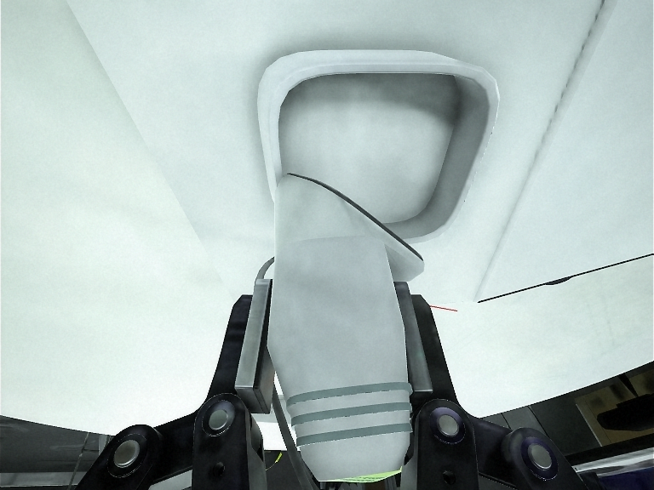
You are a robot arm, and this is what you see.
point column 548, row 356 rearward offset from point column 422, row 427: 42 cm
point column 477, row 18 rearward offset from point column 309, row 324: 4 cm
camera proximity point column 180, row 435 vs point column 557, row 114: point column 180, row 435
